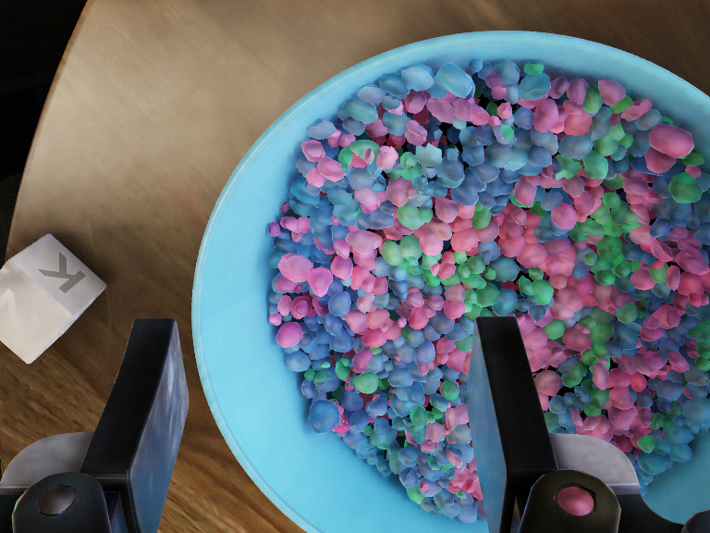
Input: The block seen at (50, 293) vs the surface at (595, 522), which is nearer the lens?
Output: The surface at (595, 522)
Input: The surface at (169, 425) vs the surface at (371, 185), which is nearer the lens?
Output: The surface at (169, 425)
Input: The surface at (33, 268) vs the surface at (115, 417), which is nearer the lens?
Output: The surface at (115, 417)
Input: The surface at (334, 188) vs the surface at (525, 445), which is nearer the lens?
Output: The surface at (525, 445)
Input: Estimate how far the block seen at (50, 293) lies from the surface at (525, 445) in the physical scene. A rough figure will do.
Output: 22cm
